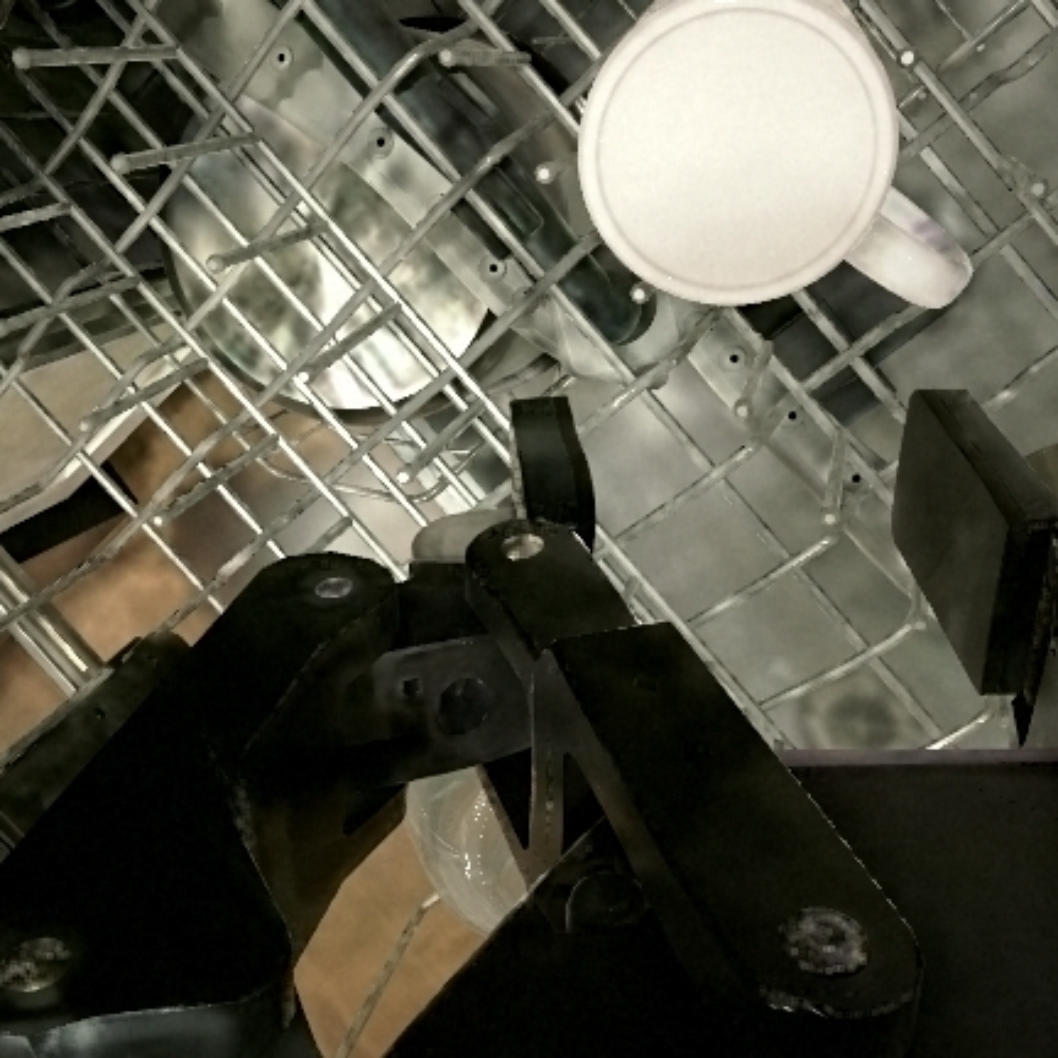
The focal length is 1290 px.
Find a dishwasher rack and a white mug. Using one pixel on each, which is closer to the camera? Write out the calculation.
Dishwasher rack: at (331, 99), depth ≈ 49.2 cm
White mug: at (740, 199), depth ≈ 34.1 cm
Compare the depths: 34.1 < 49.2
Closer to the camera: white mug
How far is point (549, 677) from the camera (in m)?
0.104
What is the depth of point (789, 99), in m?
0.328
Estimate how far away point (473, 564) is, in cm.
12.2
